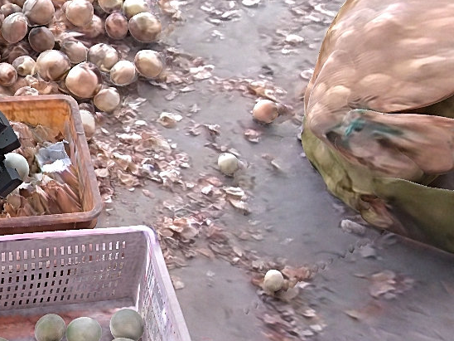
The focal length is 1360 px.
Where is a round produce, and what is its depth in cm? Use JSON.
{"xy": [132, 322], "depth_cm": 311.8}
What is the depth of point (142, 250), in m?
3.096
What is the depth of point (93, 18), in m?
3.794
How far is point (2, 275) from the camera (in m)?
3.069
